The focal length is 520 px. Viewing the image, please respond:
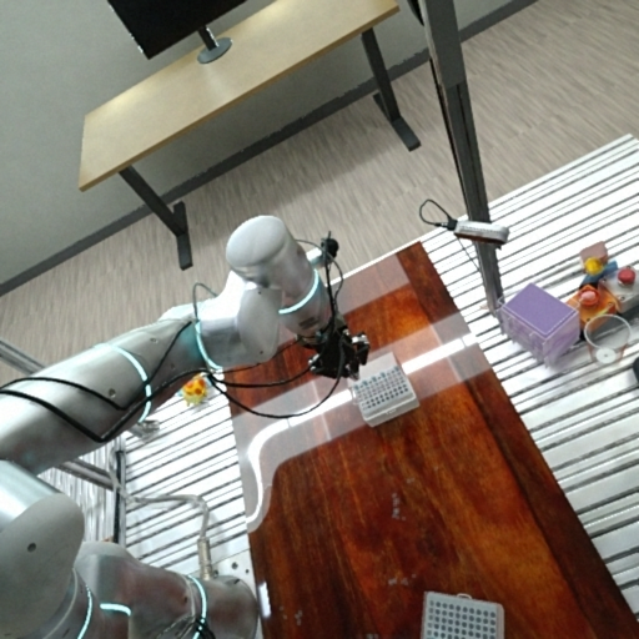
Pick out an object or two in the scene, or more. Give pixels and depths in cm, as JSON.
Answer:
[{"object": "purple plastic box", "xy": [543, 328], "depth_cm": 94.9}, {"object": "toy", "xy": [595, 273], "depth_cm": 102.8}, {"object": "white pipette tip holder", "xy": [387, 380], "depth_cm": 104.1}, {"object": "clear plastic cup", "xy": [612, 342], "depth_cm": 100.1}]

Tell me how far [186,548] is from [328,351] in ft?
1.90

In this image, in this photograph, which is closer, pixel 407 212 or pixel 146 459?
pixel 146 459

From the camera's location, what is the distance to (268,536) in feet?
3.48

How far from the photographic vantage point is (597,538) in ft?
2.79

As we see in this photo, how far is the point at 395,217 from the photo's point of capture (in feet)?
8.20

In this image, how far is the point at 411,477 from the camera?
1025mm

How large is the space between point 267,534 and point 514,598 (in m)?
0.48

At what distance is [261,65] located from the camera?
90.62 inches

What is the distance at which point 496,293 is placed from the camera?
108.8 centimetres

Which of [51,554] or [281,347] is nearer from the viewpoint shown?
[51,554]

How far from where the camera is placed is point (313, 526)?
1.05 m

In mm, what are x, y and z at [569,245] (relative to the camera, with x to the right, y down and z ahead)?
(565, -168, 1170)

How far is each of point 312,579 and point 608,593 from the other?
504mm

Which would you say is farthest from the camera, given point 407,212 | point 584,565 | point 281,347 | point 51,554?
point 407,212

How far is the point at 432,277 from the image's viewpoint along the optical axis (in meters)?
1.27

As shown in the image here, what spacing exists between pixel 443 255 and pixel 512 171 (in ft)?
4.32

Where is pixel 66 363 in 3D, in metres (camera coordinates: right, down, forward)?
(-0.253, 0.044, 0.518)
